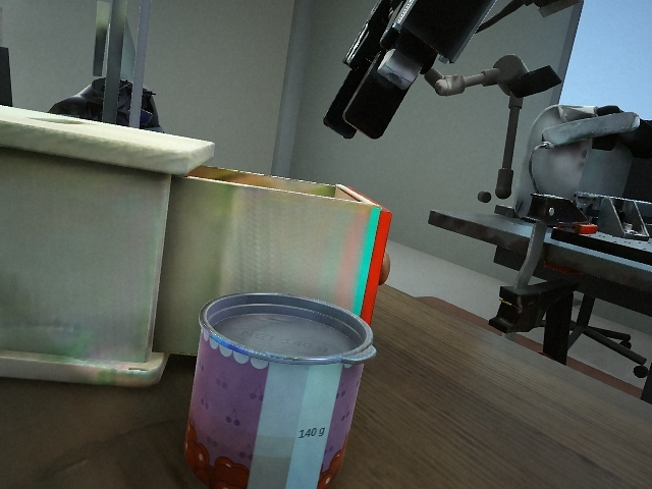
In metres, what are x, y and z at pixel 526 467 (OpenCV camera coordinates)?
(0.088, 0.098, 0.217)

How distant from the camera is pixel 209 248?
0.233 metres

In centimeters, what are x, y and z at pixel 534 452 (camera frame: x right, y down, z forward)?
(9.7, 9.7, 23.0)

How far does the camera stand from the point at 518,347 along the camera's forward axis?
1.199 feet

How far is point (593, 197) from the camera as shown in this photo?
553 millimetres

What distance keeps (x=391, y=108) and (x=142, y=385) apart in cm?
17.7

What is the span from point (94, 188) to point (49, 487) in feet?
0.372

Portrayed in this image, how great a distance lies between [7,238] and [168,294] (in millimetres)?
70

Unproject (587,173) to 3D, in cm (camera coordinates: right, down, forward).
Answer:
(33.4, -9.0, 63.2)

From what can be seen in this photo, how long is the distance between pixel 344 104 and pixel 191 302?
15.5 centimetres

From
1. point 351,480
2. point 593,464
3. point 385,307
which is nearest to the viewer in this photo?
point 351,480

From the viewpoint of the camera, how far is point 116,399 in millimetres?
215

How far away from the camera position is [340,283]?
0.806 ft

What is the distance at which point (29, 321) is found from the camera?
0.716 ft

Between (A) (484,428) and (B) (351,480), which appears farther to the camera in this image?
(A) (484,428)

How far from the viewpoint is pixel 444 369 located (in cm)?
30.6

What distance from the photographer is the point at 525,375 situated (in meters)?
0.317

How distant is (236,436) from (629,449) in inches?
7.95

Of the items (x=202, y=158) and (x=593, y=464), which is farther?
(x=202, y=158)

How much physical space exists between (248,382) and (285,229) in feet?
0.298

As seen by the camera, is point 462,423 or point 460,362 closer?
point 462,423

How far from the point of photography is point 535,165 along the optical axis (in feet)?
2.037

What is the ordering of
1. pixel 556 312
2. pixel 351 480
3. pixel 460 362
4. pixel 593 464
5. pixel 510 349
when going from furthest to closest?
pixel 556 312 → pixel 510 349 → pixel 460 362 → pixel 593 464 → pixel 351 480
